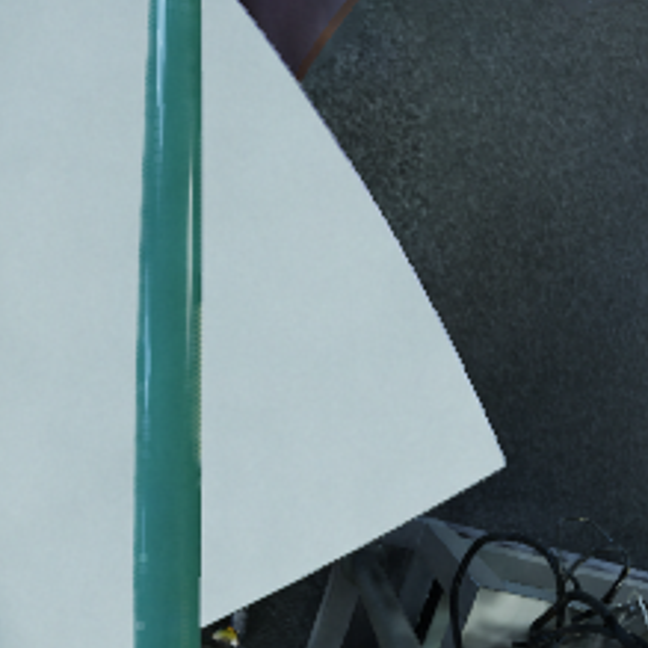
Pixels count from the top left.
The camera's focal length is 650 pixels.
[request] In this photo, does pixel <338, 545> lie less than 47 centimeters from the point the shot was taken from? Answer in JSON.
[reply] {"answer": true}
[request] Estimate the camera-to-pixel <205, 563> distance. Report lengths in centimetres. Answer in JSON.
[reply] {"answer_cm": 20.8}
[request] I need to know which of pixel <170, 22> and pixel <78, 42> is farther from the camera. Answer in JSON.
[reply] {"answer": "pixel <78, 42>"}
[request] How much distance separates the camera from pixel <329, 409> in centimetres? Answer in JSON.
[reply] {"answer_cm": 21.4}
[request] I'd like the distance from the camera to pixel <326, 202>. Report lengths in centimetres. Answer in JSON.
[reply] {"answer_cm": 21.4}
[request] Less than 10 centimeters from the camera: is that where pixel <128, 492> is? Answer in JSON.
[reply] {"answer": false}
